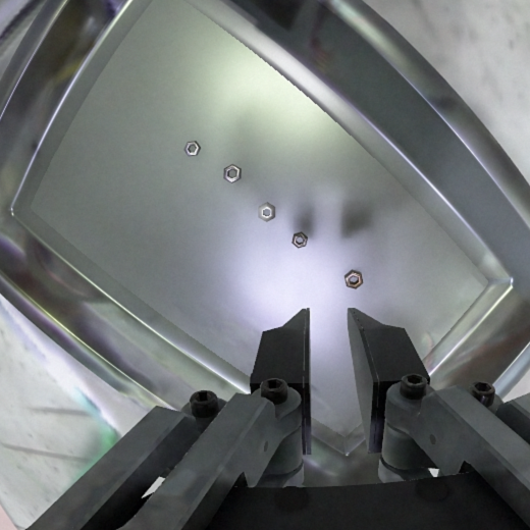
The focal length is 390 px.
- Checking alignment with the spot at (121, 227): does the arm go left or right? Return JSON.
- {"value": "left"}
- Please give the three-axis offset from the jaws to the spot at (437, 358). (Unit: millimetres) Return JSON. Use signs: + is right and down and forward.
- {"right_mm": 65, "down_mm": 50, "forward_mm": 56}
- With 130 mm more along my pointing direction, would I still be short of the spot at (121, 227)? Return JSON.
- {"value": false}
- How much up or down, in tool terms, separates the jaws' aim from the spot at (121, 227) in millimetres? Return JSON. Positive means down.
- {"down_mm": -23}
